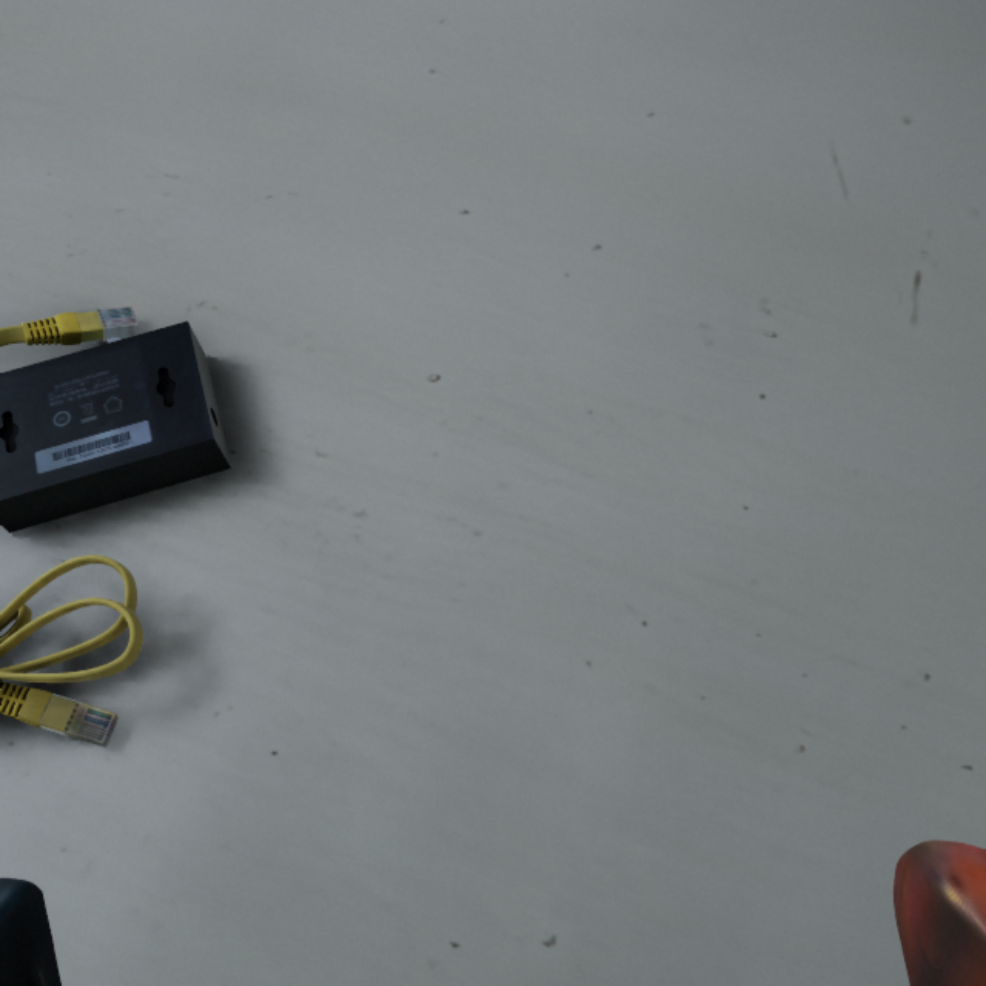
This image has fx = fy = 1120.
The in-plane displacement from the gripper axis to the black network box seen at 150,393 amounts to 12cm left and 4cm down.
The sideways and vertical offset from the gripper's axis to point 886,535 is 14cm right and 8cm down.
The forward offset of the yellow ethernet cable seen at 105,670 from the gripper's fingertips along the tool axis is 20cm.
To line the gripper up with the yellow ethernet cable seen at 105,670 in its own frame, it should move 12cm left and 11cm down.
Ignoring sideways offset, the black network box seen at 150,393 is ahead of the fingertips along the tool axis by 28cm.
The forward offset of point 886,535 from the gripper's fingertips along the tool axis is 25cm.
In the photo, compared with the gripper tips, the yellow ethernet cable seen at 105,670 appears higher.
